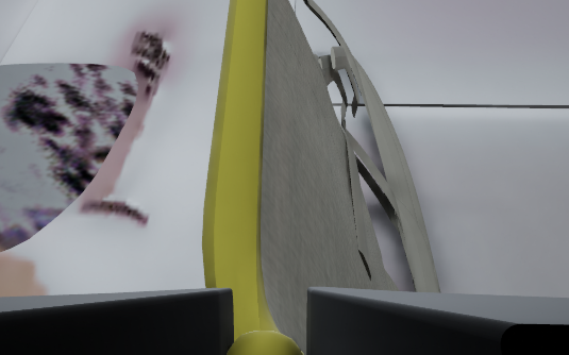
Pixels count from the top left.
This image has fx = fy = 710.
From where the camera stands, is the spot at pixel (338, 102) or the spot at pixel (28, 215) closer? spot at pixel (28, 215)
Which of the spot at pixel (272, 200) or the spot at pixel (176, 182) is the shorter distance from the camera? spot at pixel (272, 200)
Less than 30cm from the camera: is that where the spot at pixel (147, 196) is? No
